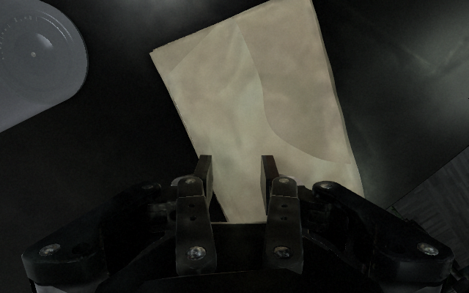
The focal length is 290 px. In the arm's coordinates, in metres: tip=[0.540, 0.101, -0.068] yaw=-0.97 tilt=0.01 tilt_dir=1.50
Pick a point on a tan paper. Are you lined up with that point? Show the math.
Tan paper: at (293, 24)
Going straight down, the gripper lands at: (237, 153)
Gap right in the image ~ 0.035 m
Gap up in the image ~ 0.088 m
Image right, in the arm's axes = (cos(yaw), sin(yaw)) = (cos(-0.97), sin(-0.97)) = (0.565, -0.825)
Image up, in the arm's axes = (-sin(yaw), cos(yaw)) = (0.825, 0.565)
Move = gap right * image right + gap up * image up = 0.035 * (0.565, -0.825) + 0.088 * (0.825, 0.565) = (0.092, 0.021) m
Target = tip + move = (0.540, 0.101) + (0.092, 0.021) = (0.632, 0.122) m
Length of the move = sqrt(0.092**2 + 0.021**2) = 0.094 m
Lined up (within 0.02 m)? 0.094 >= 0.02, so no
